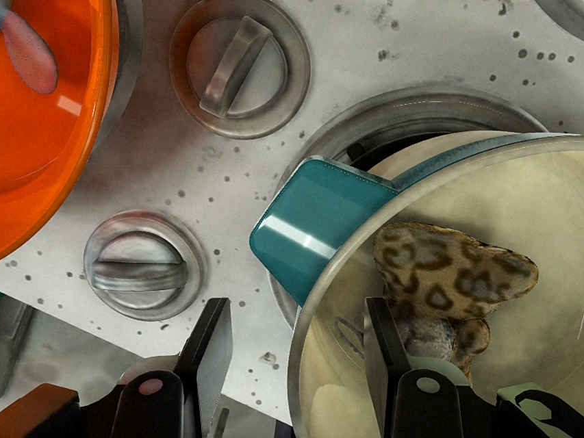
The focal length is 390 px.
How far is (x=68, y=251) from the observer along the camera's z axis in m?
0.179

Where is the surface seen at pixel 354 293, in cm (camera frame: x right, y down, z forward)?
(2.5, 2.9, 15.0)

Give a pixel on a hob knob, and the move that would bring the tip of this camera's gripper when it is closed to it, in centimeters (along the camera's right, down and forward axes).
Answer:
(232, 47), offset (-2.2, -9.0, 0.1)

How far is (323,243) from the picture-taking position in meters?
0.087

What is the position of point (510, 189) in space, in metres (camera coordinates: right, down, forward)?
(0.078, -0.010, 0.135)

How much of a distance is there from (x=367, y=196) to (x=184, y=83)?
0.322ft

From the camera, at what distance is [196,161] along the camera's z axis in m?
0.162

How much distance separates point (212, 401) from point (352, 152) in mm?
95

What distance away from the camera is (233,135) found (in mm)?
153

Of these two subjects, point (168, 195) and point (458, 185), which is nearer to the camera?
point (458, 185)

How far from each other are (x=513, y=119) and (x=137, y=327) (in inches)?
7.26

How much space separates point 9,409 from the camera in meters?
0.075

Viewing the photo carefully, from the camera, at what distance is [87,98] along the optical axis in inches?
4.02

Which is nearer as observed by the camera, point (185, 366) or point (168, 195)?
point (185, 366)

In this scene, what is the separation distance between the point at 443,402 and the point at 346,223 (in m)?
0.040

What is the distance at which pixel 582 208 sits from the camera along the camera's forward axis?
0.440ft

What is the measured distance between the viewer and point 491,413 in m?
0.077

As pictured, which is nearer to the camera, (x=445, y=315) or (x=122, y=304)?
(x=445, y=315)
